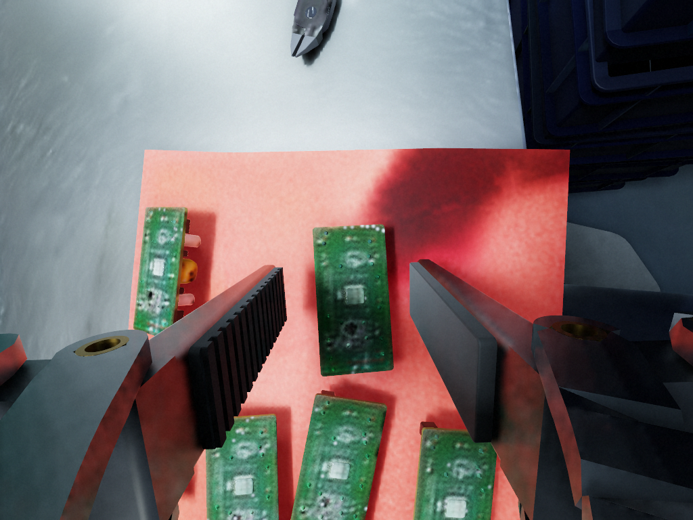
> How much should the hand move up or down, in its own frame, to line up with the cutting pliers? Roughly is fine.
Go 11 centimeters up.
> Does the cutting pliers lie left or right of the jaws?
Left, as far as I can tell.
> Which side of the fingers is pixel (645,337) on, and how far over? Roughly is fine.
That's 29 centimeters to the right.
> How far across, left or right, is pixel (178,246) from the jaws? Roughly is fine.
Approximately 7 centimeters to the left.
